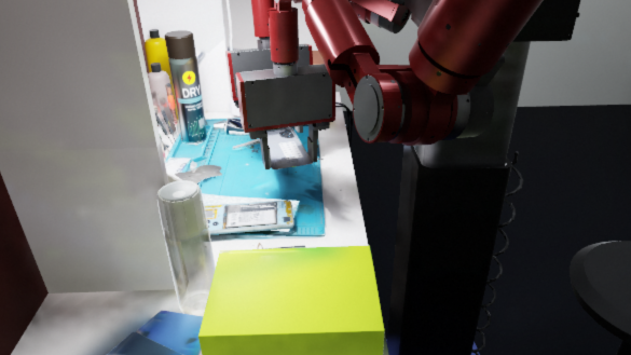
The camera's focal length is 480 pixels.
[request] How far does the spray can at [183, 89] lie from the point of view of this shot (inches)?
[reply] 37.6 inches.
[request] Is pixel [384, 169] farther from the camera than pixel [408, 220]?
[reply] Yep.
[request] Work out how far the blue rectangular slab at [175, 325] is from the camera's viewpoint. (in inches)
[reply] 22.7 inches.
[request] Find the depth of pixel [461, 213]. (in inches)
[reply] 34.8 inches.
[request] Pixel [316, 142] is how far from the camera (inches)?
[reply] 31.8 inches.
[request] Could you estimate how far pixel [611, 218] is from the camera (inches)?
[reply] 80.6 inches.
